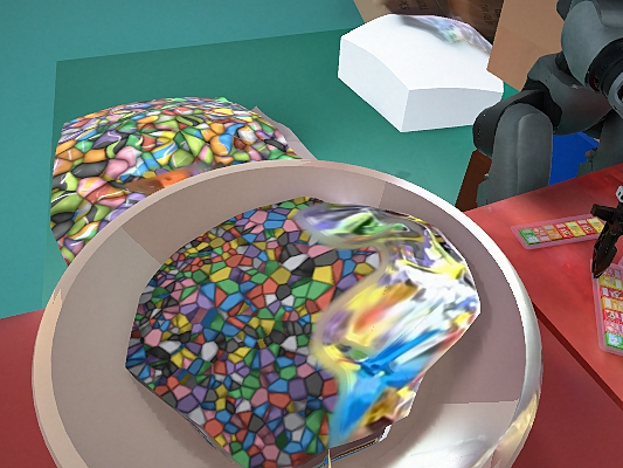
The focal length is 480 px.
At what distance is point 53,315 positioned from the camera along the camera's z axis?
0.382m

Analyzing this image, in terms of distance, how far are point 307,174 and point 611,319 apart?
37.7 cm

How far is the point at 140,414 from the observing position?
15.61 inches

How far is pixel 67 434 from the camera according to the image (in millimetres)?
323

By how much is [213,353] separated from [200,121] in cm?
69.8

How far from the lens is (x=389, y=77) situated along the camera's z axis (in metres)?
1.906

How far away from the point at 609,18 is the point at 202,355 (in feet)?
1.808

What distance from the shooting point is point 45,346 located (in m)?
0.363

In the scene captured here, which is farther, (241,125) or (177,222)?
(241,125)

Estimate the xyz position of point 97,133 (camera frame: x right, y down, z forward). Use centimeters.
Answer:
(-44.4, -20.8, 98.8)

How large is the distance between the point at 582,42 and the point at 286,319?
1.459ft

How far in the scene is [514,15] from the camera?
1.127 meters

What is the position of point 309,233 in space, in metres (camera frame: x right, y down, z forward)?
(-0.002, -0.001, 0.495)

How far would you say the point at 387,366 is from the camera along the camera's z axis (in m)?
0.424

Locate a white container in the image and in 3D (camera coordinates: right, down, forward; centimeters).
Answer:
(440, 84), at (49.7, -57.7, 185.3)

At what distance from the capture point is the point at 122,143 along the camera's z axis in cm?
94.8

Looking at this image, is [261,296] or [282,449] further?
[261,296]
